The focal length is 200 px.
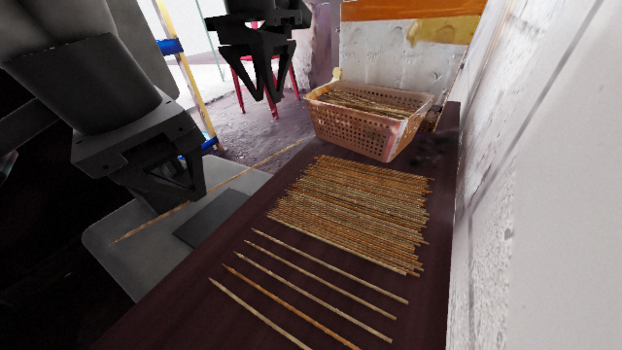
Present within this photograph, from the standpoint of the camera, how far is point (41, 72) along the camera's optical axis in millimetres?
105

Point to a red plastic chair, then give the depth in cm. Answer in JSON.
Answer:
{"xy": [232, 72], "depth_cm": 152.9}

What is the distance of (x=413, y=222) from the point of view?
30.1cm

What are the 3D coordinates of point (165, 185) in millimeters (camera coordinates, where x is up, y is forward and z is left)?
(-9, 180, 129)

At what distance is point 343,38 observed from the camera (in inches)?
19.28

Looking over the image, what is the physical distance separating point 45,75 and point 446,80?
0.550 metres

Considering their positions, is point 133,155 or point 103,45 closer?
point 103,45

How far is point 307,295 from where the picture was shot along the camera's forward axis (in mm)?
235

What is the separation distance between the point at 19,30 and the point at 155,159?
0.280 feet

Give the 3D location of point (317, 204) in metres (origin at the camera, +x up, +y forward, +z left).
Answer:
(-0.051, 0.348, -0.011)

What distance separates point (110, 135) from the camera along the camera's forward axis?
4.98 inches

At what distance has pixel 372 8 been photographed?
42.6cm

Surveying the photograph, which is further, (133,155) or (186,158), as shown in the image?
(186,158)

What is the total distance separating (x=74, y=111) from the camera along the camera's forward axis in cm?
11.9

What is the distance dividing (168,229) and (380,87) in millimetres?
660

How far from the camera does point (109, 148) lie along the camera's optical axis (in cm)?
11.5

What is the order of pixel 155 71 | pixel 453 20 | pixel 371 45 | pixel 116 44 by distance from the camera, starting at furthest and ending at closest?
pixel 371 45
pixel 155 71
pixel 453 20
pixel 116 44

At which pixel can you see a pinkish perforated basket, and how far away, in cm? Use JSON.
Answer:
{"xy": [397, 133], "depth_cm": 36.3}

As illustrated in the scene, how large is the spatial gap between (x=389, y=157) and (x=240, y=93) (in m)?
1.552
